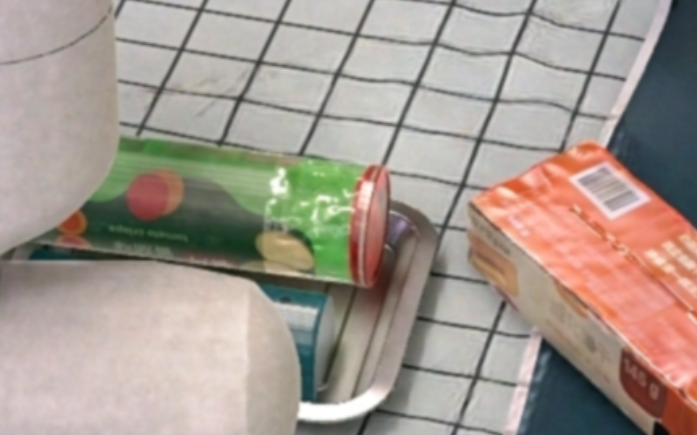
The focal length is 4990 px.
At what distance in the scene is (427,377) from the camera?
267.0 centimetres

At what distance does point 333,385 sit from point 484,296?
10.9cm

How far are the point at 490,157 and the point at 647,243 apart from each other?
16.5 cm

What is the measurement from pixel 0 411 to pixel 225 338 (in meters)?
0.10

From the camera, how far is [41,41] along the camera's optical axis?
202.9 centimetres

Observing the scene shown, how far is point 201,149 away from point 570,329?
0.744 feet

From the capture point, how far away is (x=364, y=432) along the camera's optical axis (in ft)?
8.65

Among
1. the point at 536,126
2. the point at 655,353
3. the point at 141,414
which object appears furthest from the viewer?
the point at 536,126

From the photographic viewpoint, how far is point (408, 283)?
270.0 cm

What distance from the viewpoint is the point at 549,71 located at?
286.2 cm

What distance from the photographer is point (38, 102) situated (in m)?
2.04

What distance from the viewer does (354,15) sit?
290.6 cm

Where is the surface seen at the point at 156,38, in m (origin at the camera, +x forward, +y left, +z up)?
(2.894, 0.112, 0.104)

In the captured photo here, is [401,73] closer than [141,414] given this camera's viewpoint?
No

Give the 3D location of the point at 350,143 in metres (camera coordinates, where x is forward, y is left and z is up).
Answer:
(2.817, -0.001, 0.042)

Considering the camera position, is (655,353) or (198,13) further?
(198,13)

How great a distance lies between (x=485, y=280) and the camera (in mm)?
2726

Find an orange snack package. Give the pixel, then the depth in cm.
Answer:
[605,301], 263.3 cm

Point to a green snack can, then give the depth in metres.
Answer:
(133, 204), 2.701 metres
